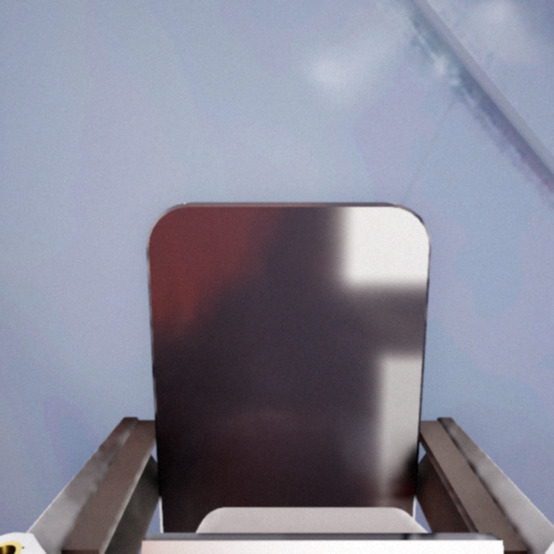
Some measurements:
Looking through the camera, pixel (x=323, y=482) is about 0.140 meters away.
Pixel (x=255, y=441) is at a depth of 0.138 meters.
Pixel (x=153, y=486) appears at a camera distance of 0.141 meters.
Looking at pixel (x=108, y=491) and pixel (x=349, y=154), what sits nearer the lens is pixel (x=108, y=491).
